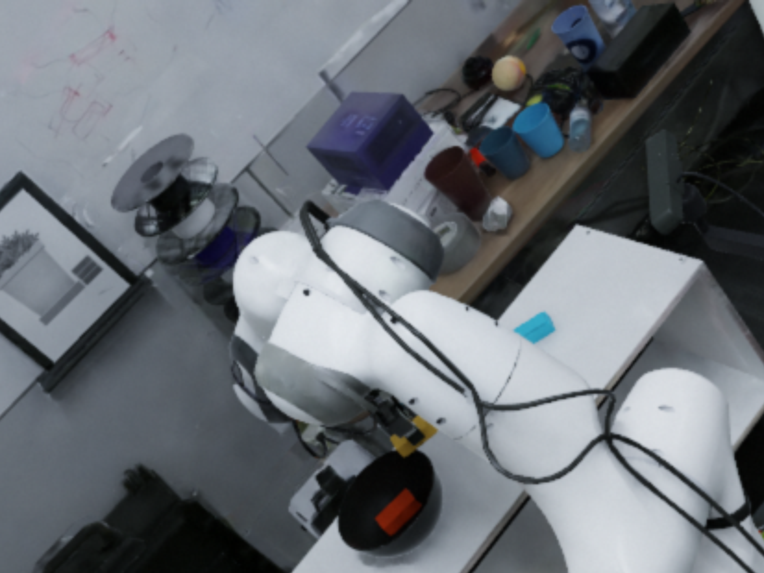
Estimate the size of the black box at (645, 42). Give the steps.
Physical size ≈ 21.5 cm
Edges: (601, 95), (676, 7)
Apparent size = sqrt((676 - 601)^2 + (95 - 7)^2) = 116 px
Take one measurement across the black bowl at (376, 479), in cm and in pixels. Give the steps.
Physical size ≈ 17.1 cm
Edges: (351, 547), (433, 465)
Apparent size = sqrt((433 - 351)^2 + (547 - 465)^2) = 116 px
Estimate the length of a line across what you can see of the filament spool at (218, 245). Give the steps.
Physical size ≈ 20.1 cm
Edges: (179, 273), (258, 218)
Apparent size = sqrt((258 - 179)^2 + (273 - 218)^2) = 96 px
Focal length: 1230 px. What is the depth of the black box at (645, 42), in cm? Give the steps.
Depth = focal length * physical size / apparent size = 1230 * 21.5 / 116 = 228.0 cm
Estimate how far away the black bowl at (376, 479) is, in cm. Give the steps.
Depth = focal length * physical size / apparent size = 1230 * 17.1 / 116 = 181.3 cm
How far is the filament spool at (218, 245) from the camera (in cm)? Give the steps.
Depth = focal length * physical size / apparent size = 1230 * 20.1 / 96 = 257.5 cm
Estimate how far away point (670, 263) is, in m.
1.853
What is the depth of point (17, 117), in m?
2.359
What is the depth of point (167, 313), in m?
2.648
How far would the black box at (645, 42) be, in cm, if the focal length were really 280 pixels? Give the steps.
Depth = focal length * physical size / apparent size = 280 * 21.5 / 116 = 51.9 cm
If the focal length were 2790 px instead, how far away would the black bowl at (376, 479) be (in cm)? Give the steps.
Depth = focal length * physical size / apparent size = 2790 * 17.1 / 116 = 411.3 cm
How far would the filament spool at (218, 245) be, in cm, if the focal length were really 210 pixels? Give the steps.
Depth = focal length * physical size / apparent size = 210 * 20.1 / 96 = 44.0 cm
